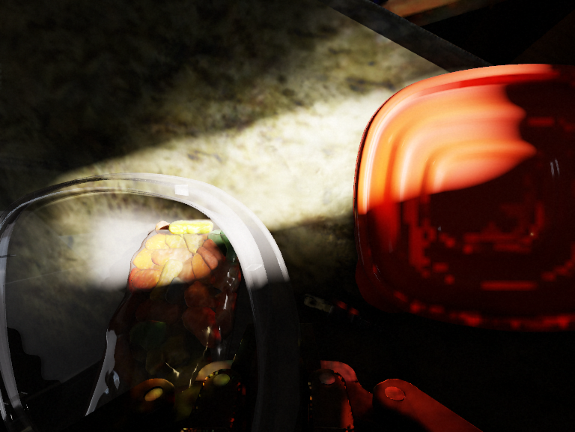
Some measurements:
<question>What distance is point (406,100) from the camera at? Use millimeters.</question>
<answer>Estimated at 166 millimeters.</answer>
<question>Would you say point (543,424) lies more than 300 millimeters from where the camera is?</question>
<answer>no</answer>
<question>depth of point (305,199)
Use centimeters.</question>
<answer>About 18.9 centimeters from the camera.</answer>
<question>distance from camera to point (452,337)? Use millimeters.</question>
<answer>Depth: 170 millimeters.</answer>
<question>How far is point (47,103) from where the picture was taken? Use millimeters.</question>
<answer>Roughly 241 millimeters from the viewpoint.</answer>
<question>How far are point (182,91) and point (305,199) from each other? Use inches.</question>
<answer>That's roughly 5.3 inches.</answer>
